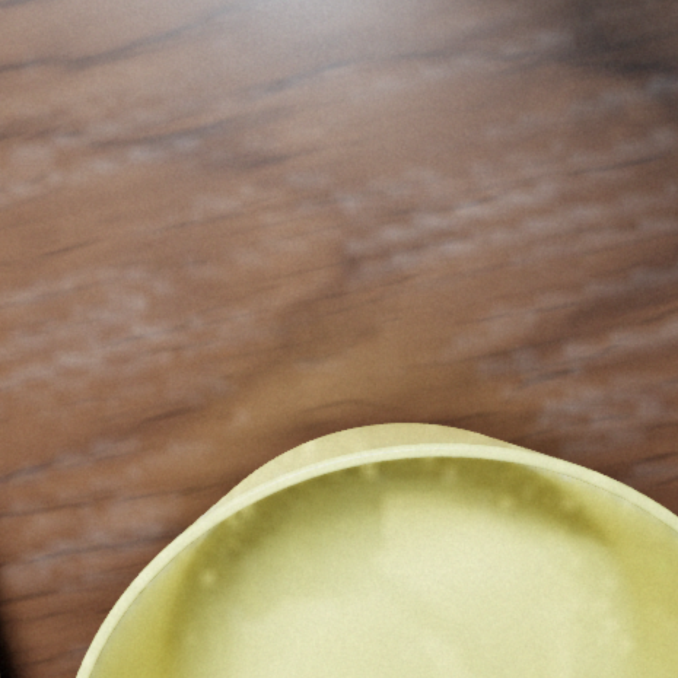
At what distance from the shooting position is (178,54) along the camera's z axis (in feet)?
0.482

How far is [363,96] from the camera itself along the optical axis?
15.0 centimetres

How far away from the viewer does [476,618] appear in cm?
16.8

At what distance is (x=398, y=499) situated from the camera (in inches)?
6.38

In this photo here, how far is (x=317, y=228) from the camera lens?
0.154m

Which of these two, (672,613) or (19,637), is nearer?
(672,613)

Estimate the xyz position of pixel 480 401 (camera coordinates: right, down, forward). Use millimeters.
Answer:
(30, 13, 163)

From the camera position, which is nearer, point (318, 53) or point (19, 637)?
point (318, 53)

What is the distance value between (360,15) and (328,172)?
3.0 centimetres

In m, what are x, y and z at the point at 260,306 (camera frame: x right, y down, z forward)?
(-0.016, -0.007, 0.157)

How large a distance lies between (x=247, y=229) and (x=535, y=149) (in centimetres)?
6.0

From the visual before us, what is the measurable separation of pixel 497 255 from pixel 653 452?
2.15 inches

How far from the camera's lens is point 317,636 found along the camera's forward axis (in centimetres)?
16.7

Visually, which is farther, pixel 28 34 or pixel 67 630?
pixel 67 630

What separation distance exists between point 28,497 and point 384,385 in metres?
0.080

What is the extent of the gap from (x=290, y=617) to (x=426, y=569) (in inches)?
1.23

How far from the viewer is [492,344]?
161 mm

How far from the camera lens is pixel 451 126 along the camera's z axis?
152 mm

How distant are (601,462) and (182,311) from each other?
0.094 metres

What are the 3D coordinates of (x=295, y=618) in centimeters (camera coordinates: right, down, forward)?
(-1.0, 6.1, 16.6)

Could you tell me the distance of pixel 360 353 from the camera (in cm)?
16.0
